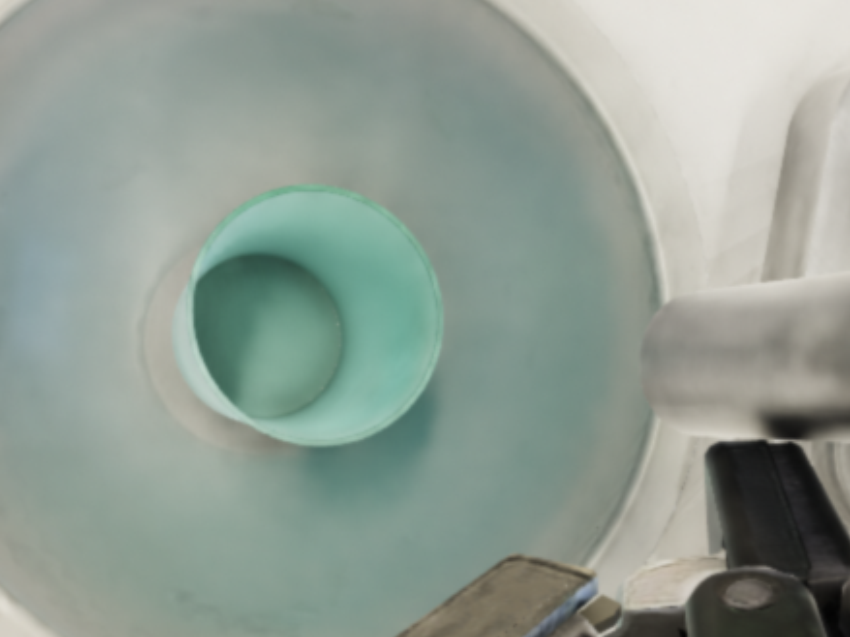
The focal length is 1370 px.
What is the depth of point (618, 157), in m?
0.271
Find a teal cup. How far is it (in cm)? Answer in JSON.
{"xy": [328, 287], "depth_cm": 31.0}
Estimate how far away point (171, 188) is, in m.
0.297
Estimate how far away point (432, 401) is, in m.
0.319
